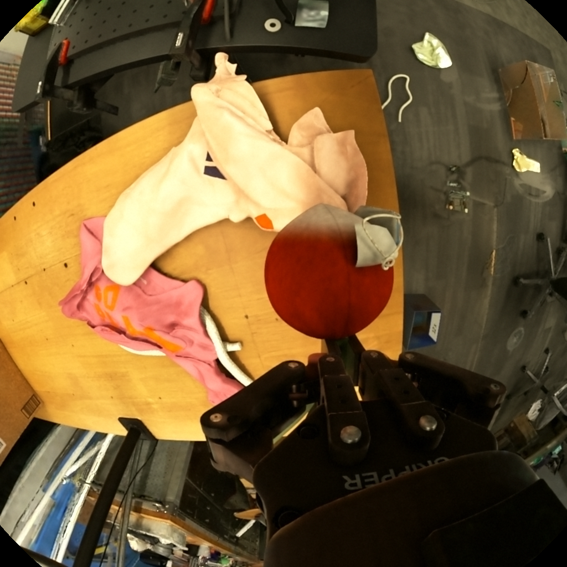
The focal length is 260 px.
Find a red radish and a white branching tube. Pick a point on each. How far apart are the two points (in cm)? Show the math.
Red radish: pixel (340, 282), depth: about 11.5 cm
White branching tube: pixel (228, 364), depth: about 35.5 cm
Offset in the image plane: about 15.8 cm
Depth offset = 35.5 - 11.5 = 24.0 cm
Total distance = sqrt(offset in the image plane^2 + depth offset^2) = sqrt(15.8^2 + 24.0^2) = 28.7 cm
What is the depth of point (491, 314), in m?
1.391
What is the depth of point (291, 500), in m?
0.050
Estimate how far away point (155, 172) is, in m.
0.244
